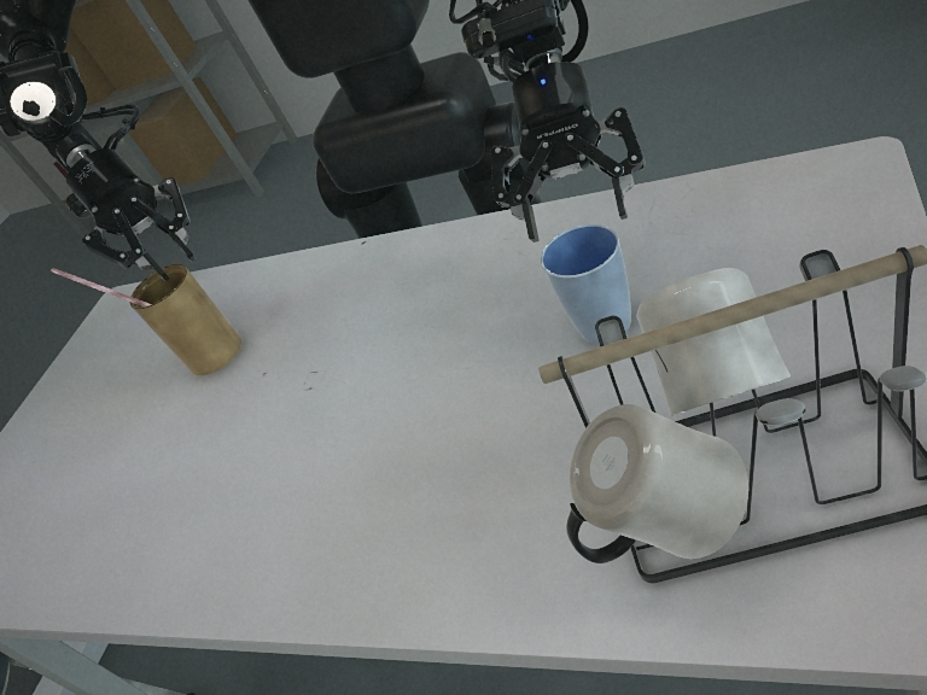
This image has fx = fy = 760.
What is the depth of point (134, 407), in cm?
103.8
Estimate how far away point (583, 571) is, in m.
0.622
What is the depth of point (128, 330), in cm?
119.8
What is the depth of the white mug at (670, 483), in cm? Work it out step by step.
Real size ≈ 12.1 cm
Edge pixels: (569, 483), (748, 483)
Apparent size = 748 - 569 = 179 px
Distance from the camera = focal length · real size / apparent size = 760 · 12.1 / 179 = 51.4 cm
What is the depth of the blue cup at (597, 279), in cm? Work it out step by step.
Real size ≈ 7.1 cm
Edge pixels: (557, 297), (625, 268)
Apparent size = √((625 - 557)² + (297 - 268)²) = 74 px
Distance from the camera = focal length · real size / apparent size = 760 · 7.1 / 74 = 72.9 cm
